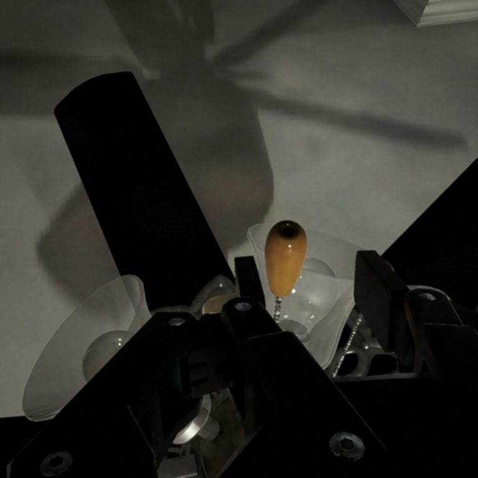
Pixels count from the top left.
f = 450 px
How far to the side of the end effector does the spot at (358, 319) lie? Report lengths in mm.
53 millimetres to the right
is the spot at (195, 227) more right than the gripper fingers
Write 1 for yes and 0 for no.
0
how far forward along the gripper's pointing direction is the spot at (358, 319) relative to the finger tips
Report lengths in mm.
82 millimetres
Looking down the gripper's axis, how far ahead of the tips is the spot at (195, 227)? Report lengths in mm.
406 millimetres
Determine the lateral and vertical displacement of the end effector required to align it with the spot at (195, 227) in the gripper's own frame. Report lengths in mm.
60 millimetres to the left, 114 millimetres down
